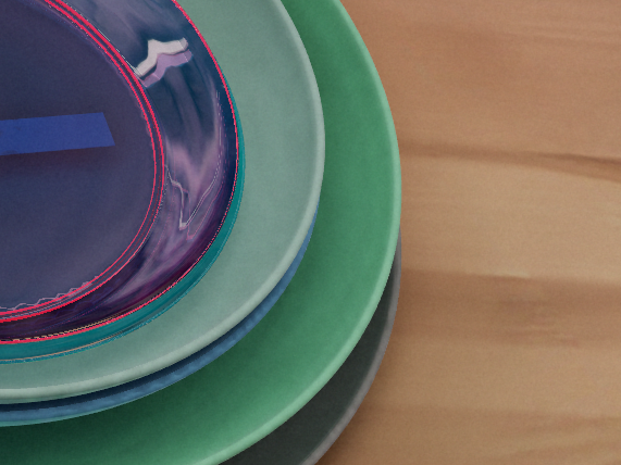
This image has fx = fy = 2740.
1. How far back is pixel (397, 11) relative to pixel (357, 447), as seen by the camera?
4.3 inches
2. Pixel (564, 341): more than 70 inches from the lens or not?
No
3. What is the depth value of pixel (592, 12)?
33.3 inches
